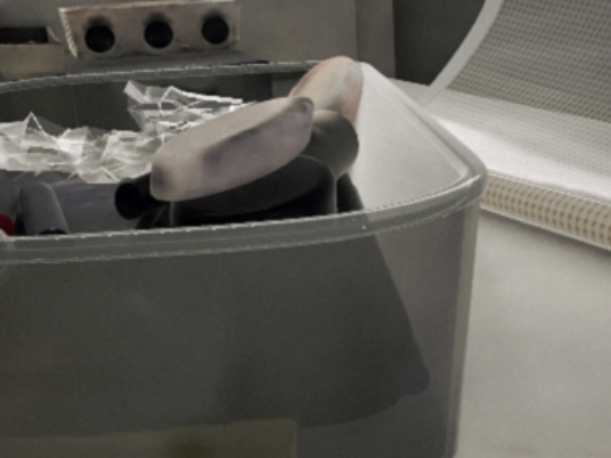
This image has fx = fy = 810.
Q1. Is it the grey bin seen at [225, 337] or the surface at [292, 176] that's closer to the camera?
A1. The grey bin seen at [225, 337]

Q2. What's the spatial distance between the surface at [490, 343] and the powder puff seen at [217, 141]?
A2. Approximately 7.2 cm

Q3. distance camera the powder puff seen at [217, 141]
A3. Approximately 16.7 cm

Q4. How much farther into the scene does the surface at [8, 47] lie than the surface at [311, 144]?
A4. Approximately 20.0 cm

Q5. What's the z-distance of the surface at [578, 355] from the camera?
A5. Approximately 16.6 cm

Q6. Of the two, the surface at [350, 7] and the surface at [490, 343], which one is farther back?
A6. The surface at [350, 7]

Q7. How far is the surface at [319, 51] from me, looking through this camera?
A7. Approximately 65.1 cm

